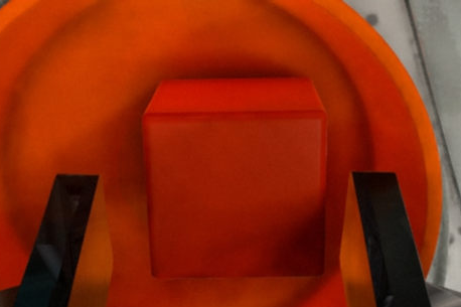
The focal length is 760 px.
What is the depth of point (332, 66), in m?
0.148
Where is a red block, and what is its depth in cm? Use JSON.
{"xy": [206, 199], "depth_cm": 12.5}
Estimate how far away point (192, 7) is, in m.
0.144
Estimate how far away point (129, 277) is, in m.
0.161
